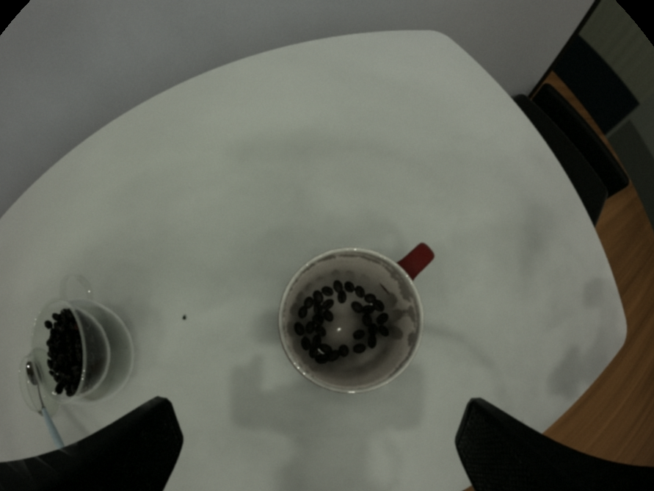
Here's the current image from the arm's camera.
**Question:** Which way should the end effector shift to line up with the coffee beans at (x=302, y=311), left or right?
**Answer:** Left

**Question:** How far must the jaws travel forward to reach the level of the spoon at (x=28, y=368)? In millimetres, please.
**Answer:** 105 millimetres

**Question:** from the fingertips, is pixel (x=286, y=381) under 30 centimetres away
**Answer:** Yep

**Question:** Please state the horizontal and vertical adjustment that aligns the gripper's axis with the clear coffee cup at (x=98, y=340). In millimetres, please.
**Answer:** Left: 174 millimetres; down: 19 millimetres

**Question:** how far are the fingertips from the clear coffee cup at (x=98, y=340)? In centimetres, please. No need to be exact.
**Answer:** 19 centimetres

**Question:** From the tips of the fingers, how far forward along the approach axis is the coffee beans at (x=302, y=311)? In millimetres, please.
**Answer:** 139 millimetres

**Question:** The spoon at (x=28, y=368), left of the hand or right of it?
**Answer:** Left

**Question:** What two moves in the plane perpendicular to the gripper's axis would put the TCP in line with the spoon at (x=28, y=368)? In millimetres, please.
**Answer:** Left: 382 millimetres; down: 93 millimetres

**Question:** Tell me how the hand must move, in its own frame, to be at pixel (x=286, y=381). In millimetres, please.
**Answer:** Left: 29 millimetres; down: 67 millimetres; forward: 128 millimetres

